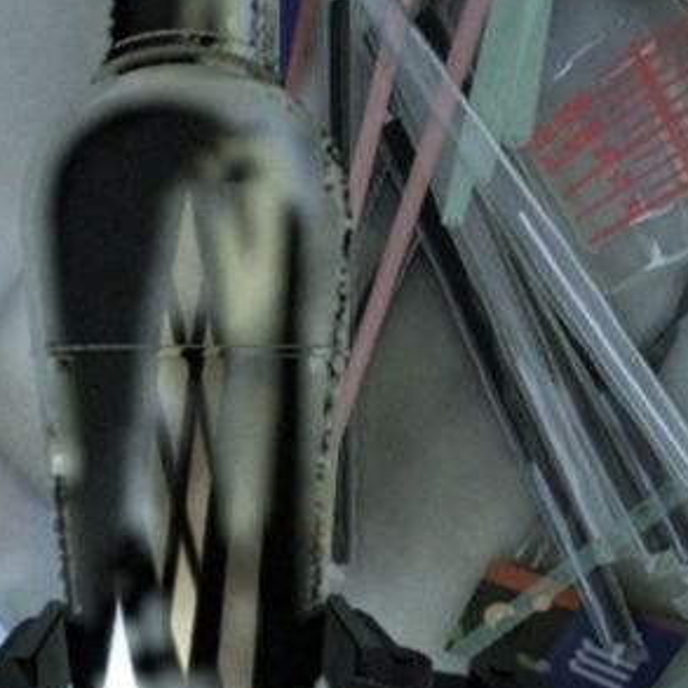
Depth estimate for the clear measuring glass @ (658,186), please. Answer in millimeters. 145mm
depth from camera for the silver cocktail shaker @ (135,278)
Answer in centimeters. 8.1cm
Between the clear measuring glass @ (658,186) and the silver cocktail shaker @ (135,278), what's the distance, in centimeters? 11.8cm
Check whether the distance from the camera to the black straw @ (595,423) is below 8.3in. yes
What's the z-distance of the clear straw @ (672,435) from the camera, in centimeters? 15.4cm
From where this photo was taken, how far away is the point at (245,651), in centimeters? 8.5cm
